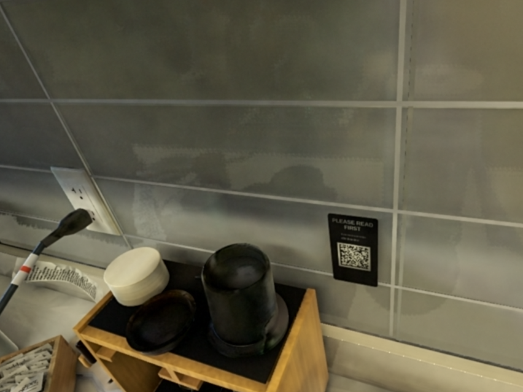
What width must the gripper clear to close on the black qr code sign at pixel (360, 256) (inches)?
2.0 inches
